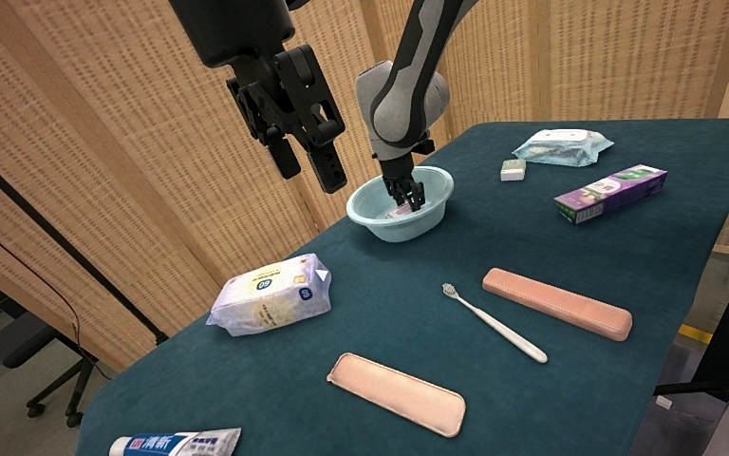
In terms of distance to the camera, which is greater: the pink toothbrush case at 521,288 or the light purple tissue pack at 274,306?
Answer:
The light purple tissue pack.
Along the viewing direction, how far away is the light blue wet wipes pack at 565,148?
Answer:
Roughly 72.3 cm.
For this image, determine the depth of the black light stand at 96,274.
Answer:
Roughly 94.9 cm.
Please report the distance between the lens and the purple toothpaste box at 585,203.
Answer:
Roughly 55.1 cm.
Who's farther from the camera here, the spot at 322,168 or the spot at 319,273?
Answer:
The spot at 319,273.
